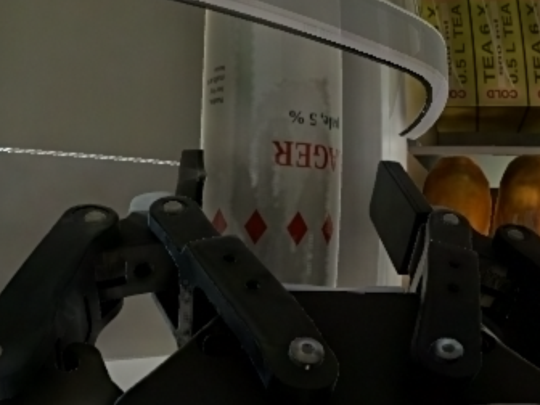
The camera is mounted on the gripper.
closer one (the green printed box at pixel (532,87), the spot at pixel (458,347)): spot at pixel (458,347)
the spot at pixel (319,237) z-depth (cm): 18
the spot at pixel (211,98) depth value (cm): 19
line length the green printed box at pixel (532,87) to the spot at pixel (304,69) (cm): 38
